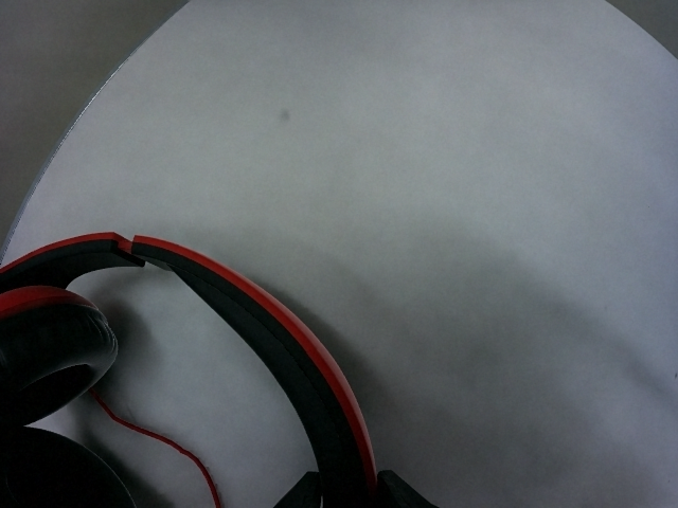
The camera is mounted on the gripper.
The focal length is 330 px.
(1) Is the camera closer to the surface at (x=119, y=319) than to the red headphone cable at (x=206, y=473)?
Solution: no
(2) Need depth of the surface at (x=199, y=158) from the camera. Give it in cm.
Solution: 15.3 cm
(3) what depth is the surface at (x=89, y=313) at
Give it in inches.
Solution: 4.2 in
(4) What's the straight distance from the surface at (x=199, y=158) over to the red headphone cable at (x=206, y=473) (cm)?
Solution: 15.6 cm
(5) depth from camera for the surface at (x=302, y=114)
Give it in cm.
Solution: 15.2 cm
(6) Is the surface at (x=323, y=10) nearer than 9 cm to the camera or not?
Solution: no
